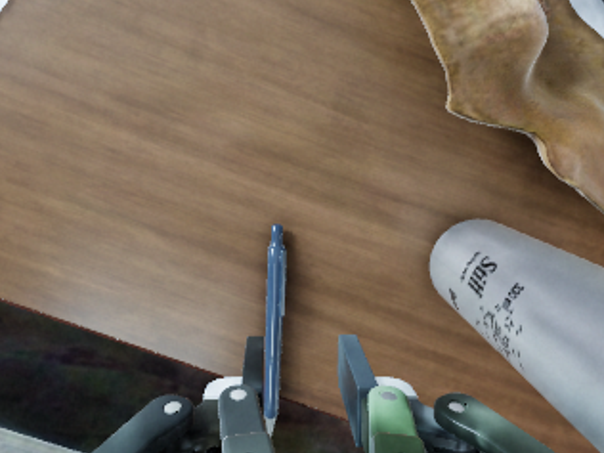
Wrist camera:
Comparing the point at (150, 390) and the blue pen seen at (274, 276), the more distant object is the point at (150, 390).
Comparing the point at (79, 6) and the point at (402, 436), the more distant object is the point at (79, 6).
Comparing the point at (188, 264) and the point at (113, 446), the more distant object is the point at (188, 264).
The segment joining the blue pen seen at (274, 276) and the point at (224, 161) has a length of 0.075m.
